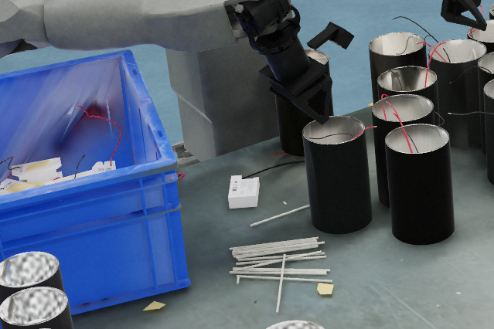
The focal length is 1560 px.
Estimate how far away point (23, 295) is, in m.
2.034
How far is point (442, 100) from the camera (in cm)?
255.9
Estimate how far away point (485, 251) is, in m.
2.294
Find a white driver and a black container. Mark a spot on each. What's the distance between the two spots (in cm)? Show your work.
White driver: at (38, 170), depth: about 251.8 cm
Black container: at (339, 179), depth: about 233.6 cm
Difference across the image: about 47.7 cm
Depth difference = 251.8 - 233.6 = 18.2 cm
Distance = sqrt(difference across the image^2 + depth difference^2) = sqrt(47.7^2 + 18.2^2) = 51.1 cm
